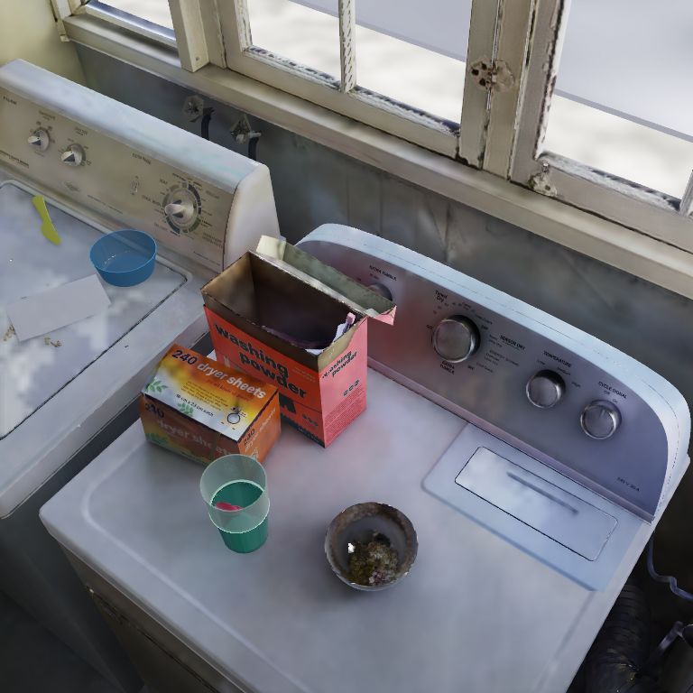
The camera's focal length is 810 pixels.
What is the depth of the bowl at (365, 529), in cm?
107.1
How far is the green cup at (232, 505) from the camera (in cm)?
106.2
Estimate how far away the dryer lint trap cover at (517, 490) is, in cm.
112.3
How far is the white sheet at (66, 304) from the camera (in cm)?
137.2
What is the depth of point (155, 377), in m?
1.157
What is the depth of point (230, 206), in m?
1.383
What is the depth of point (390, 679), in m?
1.013
